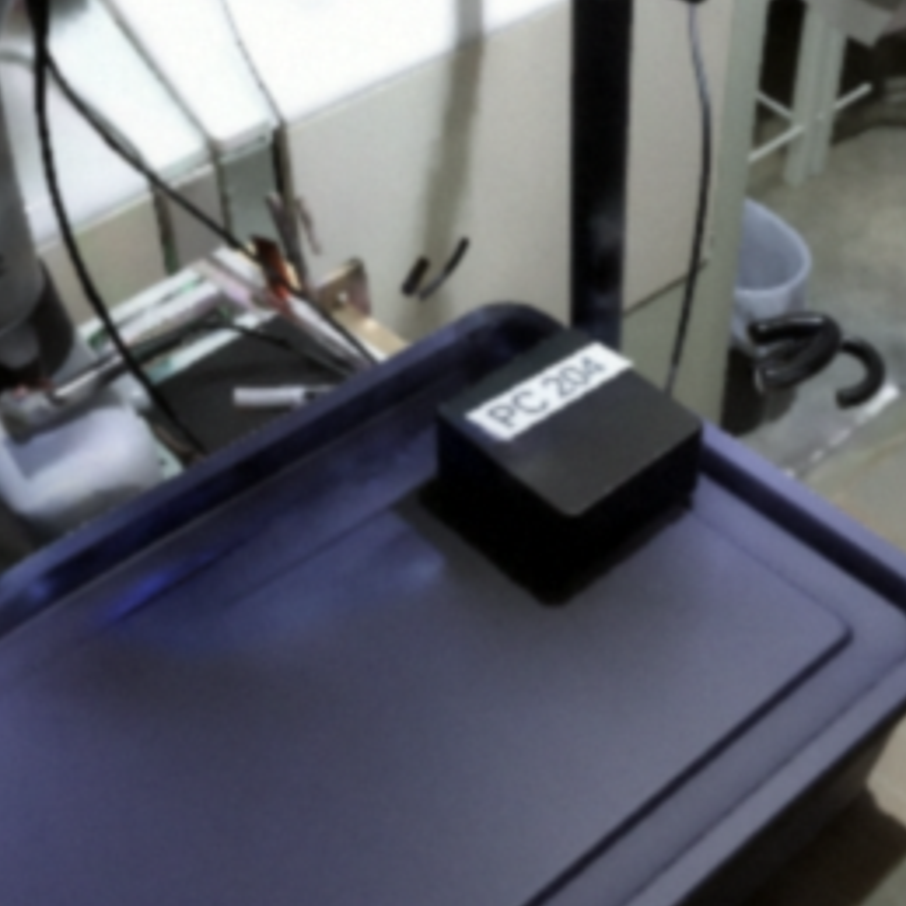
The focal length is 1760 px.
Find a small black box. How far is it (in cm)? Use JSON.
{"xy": [512, 435], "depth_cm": 99.9}
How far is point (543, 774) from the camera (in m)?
0.906
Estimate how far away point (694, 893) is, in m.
0.853
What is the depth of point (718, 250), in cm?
204.9
